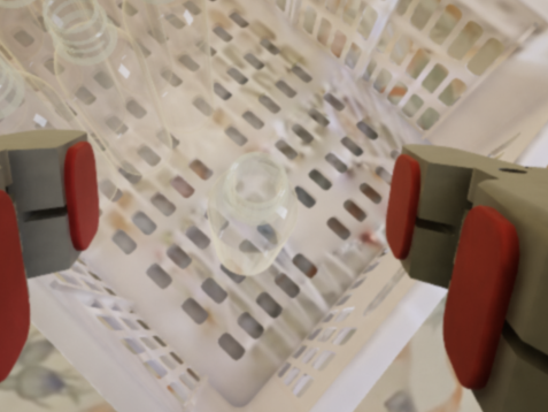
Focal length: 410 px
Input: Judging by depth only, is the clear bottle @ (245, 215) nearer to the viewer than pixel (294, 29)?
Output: yep
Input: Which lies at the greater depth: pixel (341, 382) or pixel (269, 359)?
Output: pixel (269, 359)
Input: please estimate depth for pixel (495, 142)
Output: 12.1 in
